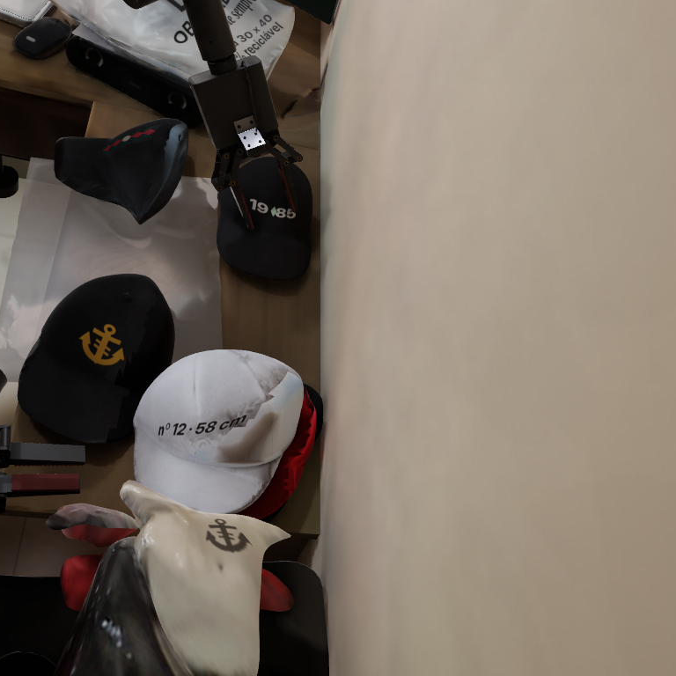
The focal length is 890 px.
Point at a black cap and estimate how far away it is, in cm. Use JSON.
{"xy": [94, 350], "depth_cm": 105.9}
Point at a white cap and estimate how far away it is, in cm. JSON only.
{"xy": [202, 412], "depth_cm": 100.3}
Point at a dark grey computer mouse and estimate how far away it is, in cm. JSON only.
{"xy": [51, 29], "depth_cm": 146.1}
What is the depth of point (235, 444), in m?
1.01
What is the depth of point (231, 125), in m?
1.19
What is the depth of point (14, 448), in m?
0.92
